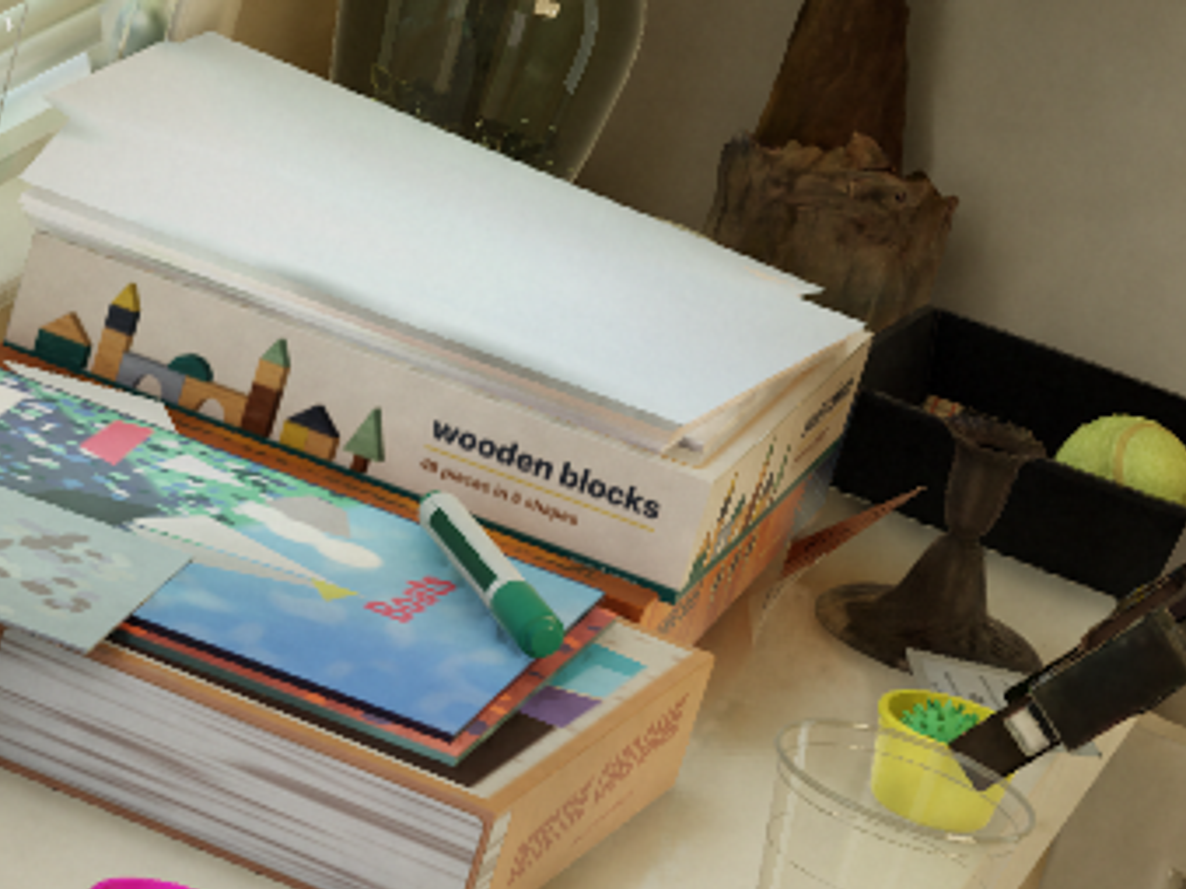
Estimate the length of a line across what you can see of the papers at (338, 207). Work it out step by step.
Actual size ≈ 30.1 cm
Edges: (49, 103), (797, 374)
Size in the image = √((797 - 49)² + (374 - 103)²) = 796 px
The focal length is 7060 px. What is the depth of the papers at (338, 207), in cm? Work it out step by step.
Depth = focal length · actual size / size in the image = 7060 · 30.1 / 796 = 267.0 cm
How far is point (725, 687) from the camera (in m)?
2.674
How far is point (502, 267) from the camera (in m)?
2.677
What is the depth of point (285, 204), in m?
2.666
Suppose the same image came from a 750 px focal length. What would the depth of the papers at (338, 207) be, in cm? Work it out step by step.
Depth = focal length · actual size / size in the image = 750 · 30.1 / 796 = 28.4 cm
